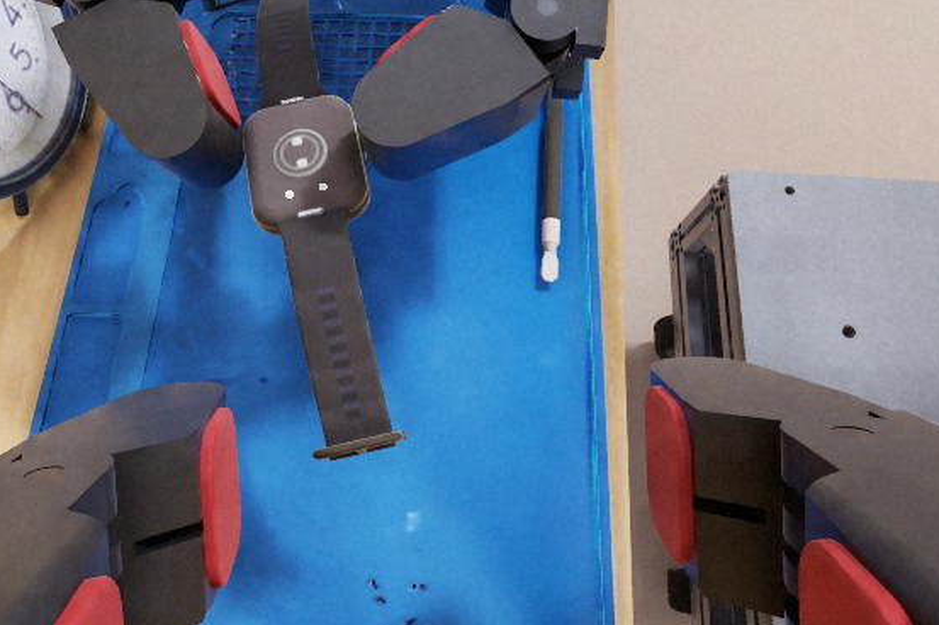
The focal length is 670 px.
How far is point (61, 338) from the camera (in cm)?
27.9
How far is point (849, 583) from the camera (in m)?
0.076
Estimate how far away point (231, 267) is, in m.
0.290
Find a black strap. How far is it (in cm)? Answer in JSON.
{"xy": [342, 403], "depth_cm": 20.4}
